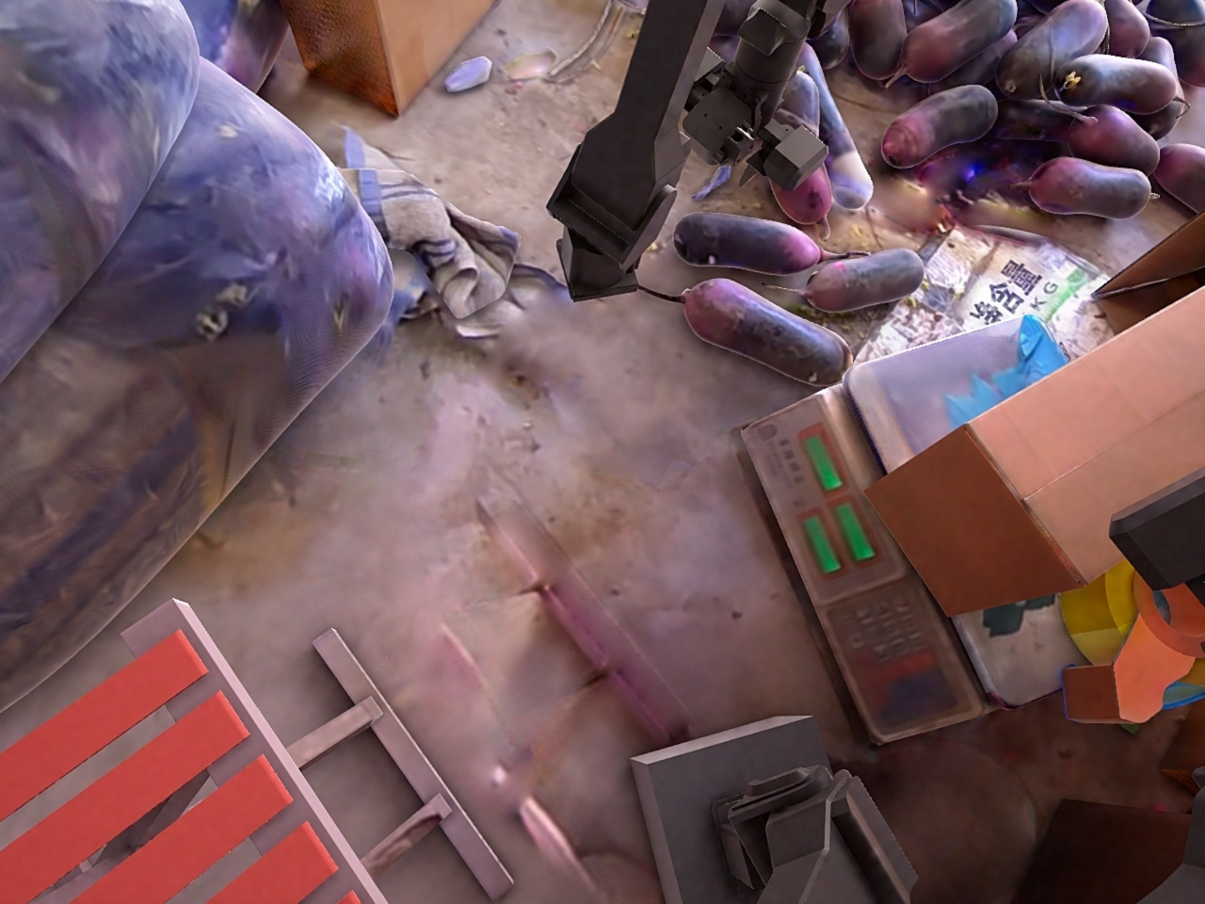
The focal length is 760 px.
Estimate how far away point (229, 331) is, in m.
0.548
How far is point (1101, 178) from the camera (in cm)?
88.9
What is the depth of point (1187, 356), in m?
0.559
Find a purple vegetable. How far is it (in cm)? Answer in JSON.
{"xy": [1096, 135], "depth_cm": 88.6}
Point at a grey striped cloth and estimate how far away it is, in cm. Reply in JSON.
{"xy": [438, 244], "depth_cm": 77.7}
